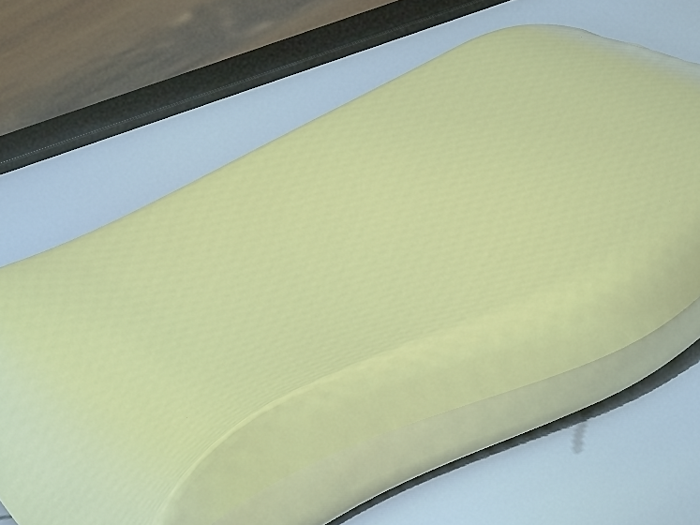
In this image, the depth of the spot at pixel (37, 214) is roughly 26 in.
Along the camera's viewing axis, the spot at pixel (65, 255) is 24 in out.
In this image, the depth of the spot at pixel (248, 306) is roughly 23 in.
The nearer to the camera, of the spot at pixel (475, 488) and the spot at pixel (99, 37), is the spot at pixel (475, 488).
